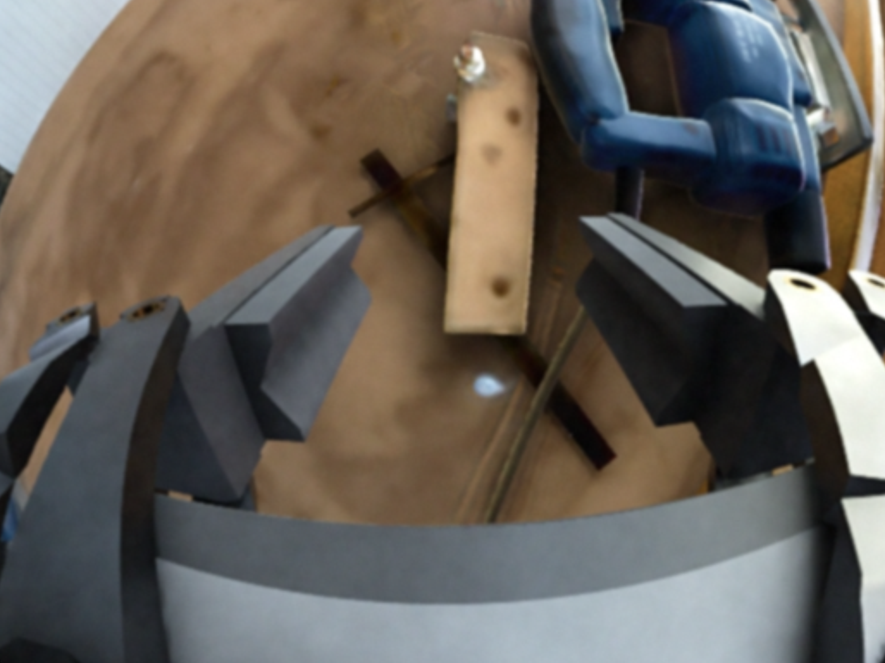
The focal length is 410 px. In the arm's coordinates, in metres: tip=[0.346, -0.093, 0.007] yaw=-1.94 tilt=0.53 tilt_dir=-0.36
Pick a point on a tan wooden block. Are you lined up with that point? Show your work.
Tan wooden block: at (491, 297)
Spot straight below the gripper: (473, 286)
Gap right in the picture ≈ 0.008 m
Gap up in the picture ≈ -0.004 m
Picture right, in the arm's axes = (cos(yaw), sin(yaw)) = (cos(-1.94), sin(-1.94)) = (-0.361, -0.933)
Picture up, in the arm's axes = (-sin(yaw), cos(yaw)) = (0.933, -0.361)
Move = gap right · picture right + gap up · picture up = 0.008 · (-0.361, -0.933) + (-0.004) · (0.933, -0.361) = (-0.007, -0.006) m
New position = tip + move = (0.346, -0.093) + (-0.007, -0.006) = (0.339, -0.099) m
Distance to move = √((-0.007)² + (-0.006)²) = 0.009 m
Lined up (within 0.02 m)? 0.009 < 0.02, so yes
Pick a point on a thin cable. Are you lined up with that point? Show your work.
Thin cable: at (508, 477)
Spot straight below the gripper: (473, 286)
Gap right in the picture ≈ 0.012 m
Gap up in the picture ≈ -0.081 m
Picture right, in the arm's axes = (cos(yaw), sin(yaw)) = (cos(-1.94), sin(-1.94)) = (-0.361, -0.933)
Picture up, in the arm's axes = (-sin(yaw), cos(yaw)) = (0.933, -0.361)
Move = gap right · picture right + gap up · picture up = 0.012 · (-0.361, -0.933) + (-0.081) · (0.933, -0.361) = (-0.080, 0.018) m
New position = tip + move = (0.346, -0.093) + (-0.080, 0.018) = (0.266, -0.075) m
Distance to move = √((-0.080)² + 0.018²) = 0.082 m
Lined up (within 0.02 m)? 0.082 ≥ 0.02, so no
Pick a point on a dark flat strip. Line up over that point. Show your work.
Dark flat strip: at (577, 424)
Spot straight below the gripper: (473, 286)
Gap right in the picture ≈ 0.046 m
Gap up in the picture ≈ -0.063 m
Picture right, in the arm's axes = (cos(yaw), sin(yaw)) = (cos(-1.94), sin(-1.94)) = (-0.361, -0.933)
Picture up, in the arm's axes = (-sin(yaw), cos(yaw)) = (0.933, -0.361)
Move = gap right · picture right + gap up · picture up = 0.046 · (-0.361, -0.933) + (-0.063) · (0.933, -0.361) = (-0.075, -0.020) m
New position = tip + move = (0.346, -0.093) + (-0.075, -0.020) = (0.271, -0.113) m
Distance to move = √((-0.075)² + (-0.020)²) = 0.078 m
Lined up before the move (within 0.02 m)? 0.078 ≥ 0.02, so no
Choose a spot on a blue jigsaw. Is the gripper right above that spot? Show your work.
Blue jigsaw: at (756, 111)
Spot straight below the gripper: (473, 286)
Gap right in the picture ≈ 0.127 m
Gap up in the picture ≈ 0.068 m
Picture right, in the arm's axes = (cos(yaw), sin(yaw)) = (cos(-1.94), sin(-1.94)) = (-0.361, -0.933)
Picture up, in the arm's axes = (-sin(yaw), cos(yaw)) = (0.933, -0.361)
Move = gap right · picture right + gap up · picture up = 0.127 · (-0.361, -0.933) + 0.068 · (0.933, -0.361) = (0.018, -0.143) m
New position = tip + move = (0.346, -0.093) + (0.018, -0.143) = (0.364, -0.236) m
Distance to move = √(0.018² + (-0.143)²) = 0.144 m
Lined up (within 0.02 m)? 0.144 ≥ 0.02, so no
